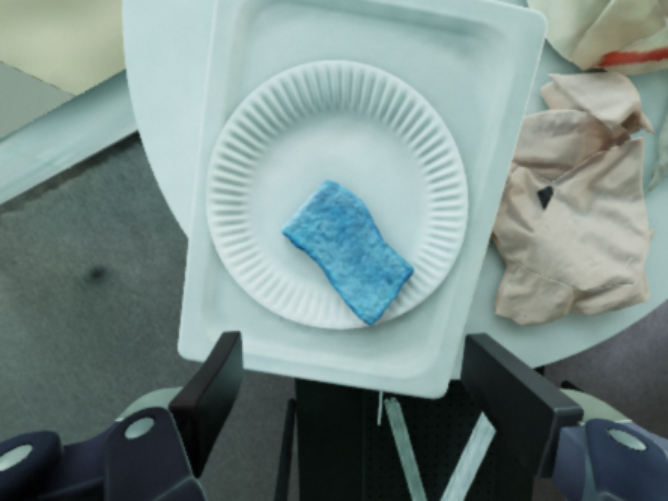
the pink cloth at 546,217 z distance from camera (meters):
0.372
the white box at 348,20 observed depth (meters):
0.190
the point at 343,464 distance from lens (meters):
0.608
